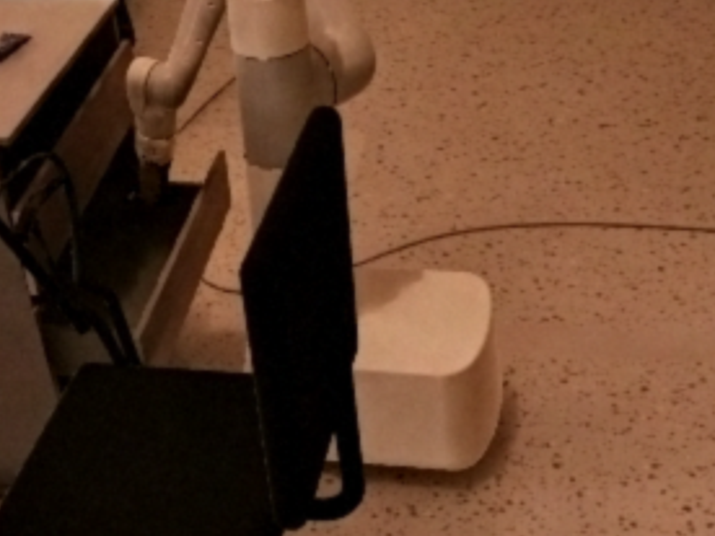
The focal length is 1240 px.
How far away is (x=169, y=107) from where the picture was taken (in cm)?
242.5

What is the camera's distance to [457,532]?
240.0 centimetres

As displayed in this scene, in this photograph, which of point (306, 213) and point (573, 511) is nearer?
point (306, 213)

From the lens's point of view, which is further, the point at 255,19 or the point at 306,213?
the point at 255,19

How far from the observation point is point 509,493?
2.479m

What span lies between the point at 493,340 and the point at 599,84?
66.05 inches

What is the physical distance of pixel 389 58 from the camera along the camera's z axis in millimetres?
4198

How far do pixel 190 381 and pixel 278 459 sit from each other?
0.515 metres

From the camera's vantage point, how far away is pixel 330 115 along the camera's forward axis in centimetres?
171.5

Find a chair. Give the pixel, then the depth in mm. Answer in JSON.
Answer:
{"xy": [182, 462], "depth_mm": 1894}

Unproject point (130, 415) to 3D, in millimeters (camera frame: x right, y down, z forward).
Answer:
(-367, 239, 1993)

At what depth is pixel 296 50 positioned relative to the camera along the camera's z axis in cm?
216.7

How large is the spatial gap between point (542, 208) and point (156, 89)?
4.308 ft

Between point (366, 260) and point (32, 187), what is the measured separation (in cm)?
119.4

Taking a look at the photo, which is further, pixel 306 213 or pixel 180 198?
pixel 180 198

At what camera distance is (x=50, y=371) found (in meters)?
2.296

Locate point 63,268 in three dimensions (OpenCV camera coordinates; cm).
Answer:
(-62.6, 0.0, 262.9)

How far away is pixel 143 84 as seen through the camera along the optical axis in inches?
95.10
